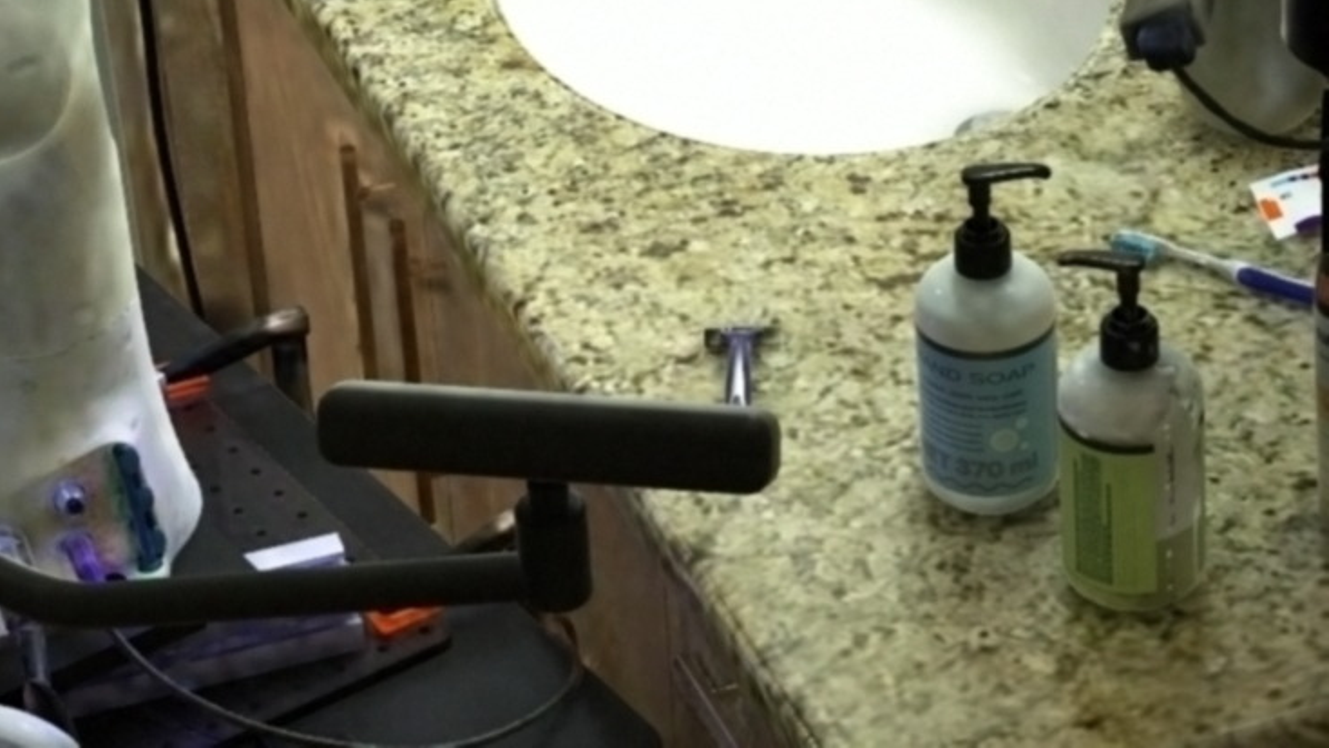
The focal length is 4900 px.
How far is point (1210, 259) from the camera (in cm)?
254.6
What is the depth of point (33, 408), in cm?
244.6
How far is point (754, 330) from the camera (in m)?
2.524
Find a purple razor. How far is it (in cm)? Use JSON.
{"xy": [763, 335], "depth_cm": 253.1}
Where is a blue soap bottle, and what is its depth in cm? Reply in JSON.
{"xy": [985, 399], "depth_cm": 234.8}
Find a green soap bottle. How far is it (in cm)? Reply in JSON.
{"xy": [1123, 498], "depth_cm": 227.6}
